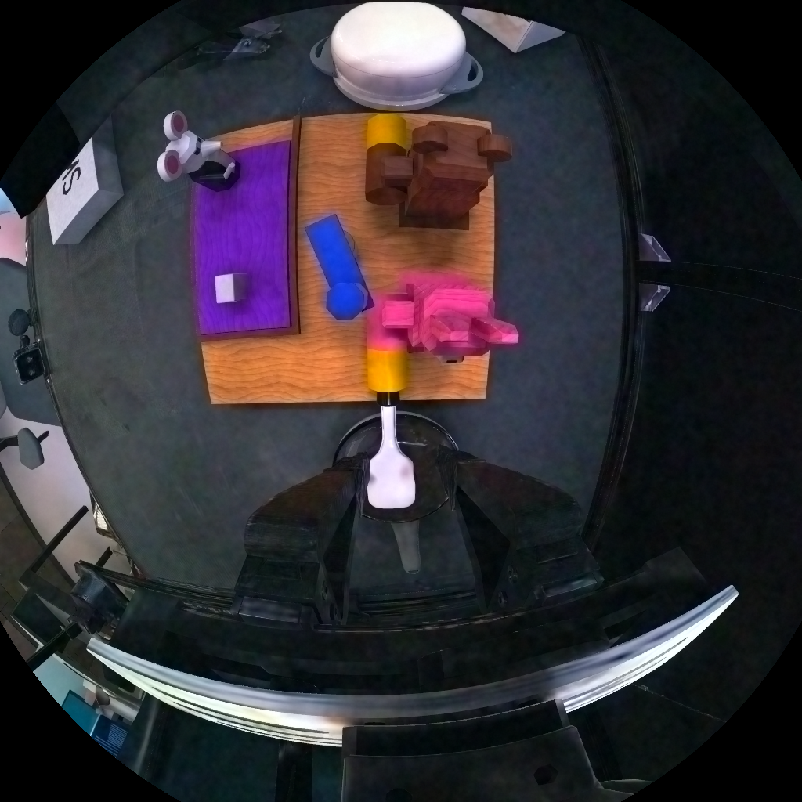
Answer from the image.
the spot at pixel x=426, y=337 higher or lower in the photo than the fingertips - Higher
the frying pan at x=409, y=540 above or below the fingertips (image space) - Below
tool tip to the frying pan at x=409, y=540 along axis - 9.3cm
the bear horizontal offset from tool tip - Right: 2.4cm
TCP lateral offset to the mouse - Left: 11.2cm
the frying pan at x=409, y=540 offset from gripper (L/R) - Right: 1.2cm
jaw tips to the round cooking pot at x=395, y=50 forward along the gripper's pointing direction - 9.5cm
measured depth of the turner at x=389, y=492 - 24.3cm
